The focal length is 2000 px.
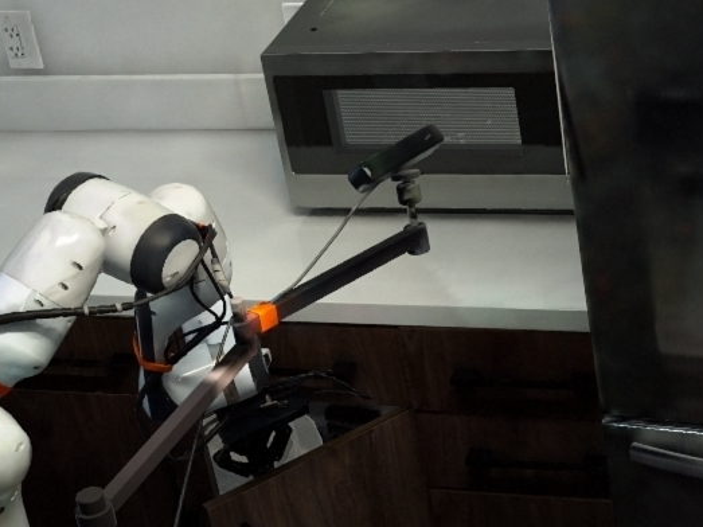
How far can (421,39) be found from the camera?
10.275 feet

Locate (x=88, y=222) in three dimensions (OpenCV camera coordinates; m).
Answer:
(-0.321, -0.050, 2.441)

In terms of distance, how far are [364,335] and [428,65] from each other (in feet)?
1.41

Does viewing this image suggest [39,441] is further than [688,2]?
Yes

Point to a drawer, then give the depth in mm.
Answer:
(464, 365), 3050 mm

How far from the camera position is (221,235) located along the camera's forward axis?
2628 mm

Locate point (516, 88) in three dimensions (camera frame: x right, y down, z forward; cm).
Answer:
(25.5, -27.0, 307.1)

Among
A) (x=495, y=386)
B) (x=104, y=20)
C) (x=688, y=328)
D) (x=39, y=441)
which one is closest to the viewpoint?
(x=688, y=328)

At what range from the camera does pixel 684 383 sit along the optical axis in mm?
2551

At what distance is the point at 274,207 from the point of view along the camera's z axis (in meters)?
3.38

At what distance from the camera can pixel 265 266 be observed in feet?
10.51

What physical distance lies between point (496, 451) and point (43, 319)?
96.3 cm

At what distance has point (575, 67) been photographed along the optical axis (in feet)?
7.80

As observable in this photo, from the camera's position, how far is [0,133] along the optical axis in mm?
3845

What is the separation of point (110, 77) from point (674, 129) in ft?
5.26

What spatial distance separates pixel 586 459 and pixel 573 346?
0.20m

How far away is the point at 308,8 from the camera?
10.904 ft

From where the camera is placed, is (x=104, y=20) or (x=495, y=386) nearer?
(x=495, y=386)
